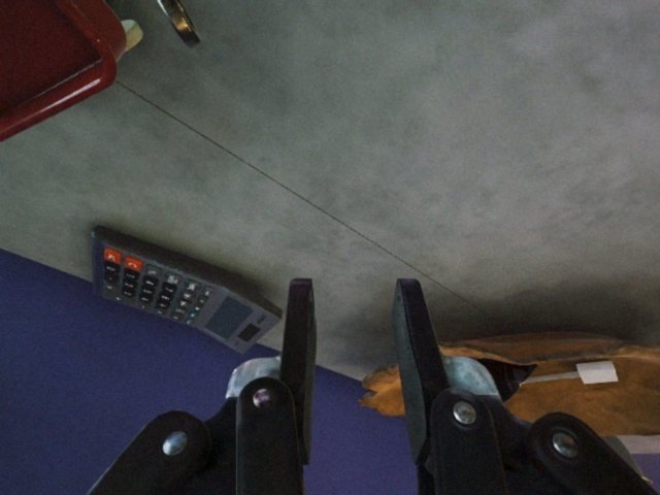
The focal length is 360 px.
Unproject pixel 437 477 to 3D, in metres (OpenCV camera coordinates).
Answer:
(0.020, 0.043, 0.068)

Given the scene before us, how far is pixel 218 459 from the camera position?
0.243ft

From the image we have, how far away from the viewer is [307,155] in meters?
0.180

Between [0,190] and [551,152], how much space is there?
313 millimetres

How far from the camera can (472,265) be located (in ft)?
0.791

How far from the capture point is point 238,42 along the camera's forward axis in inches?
5.48

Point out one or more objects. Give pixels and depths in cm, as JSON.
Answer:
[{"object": "gray calculator", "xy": [205, 294], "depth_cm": 27.5}, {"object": "white adapter", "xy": [592, 373], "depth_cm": 31.6}]

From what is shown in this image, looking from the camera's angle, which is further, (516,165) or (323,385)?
(323,385)

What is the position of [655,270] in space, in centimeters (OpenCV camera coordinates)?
(20.1, 1.4, 22.5)

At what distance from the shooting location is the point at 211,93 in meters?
0.158

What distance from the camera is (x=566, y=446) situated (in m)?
0.070

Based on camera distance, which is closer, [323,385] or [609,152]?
[609,152]

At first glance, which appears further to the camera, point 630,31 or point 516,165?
point 516,165

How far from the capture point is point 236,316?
294 millimetres

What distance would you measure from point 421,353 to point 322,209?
134 mm

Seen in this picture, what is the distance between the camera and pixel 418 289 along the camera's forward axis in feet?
0.350

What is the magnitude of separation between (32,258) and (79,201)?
0.375 feet

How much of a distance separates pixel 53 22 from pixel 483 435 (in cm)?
16.5
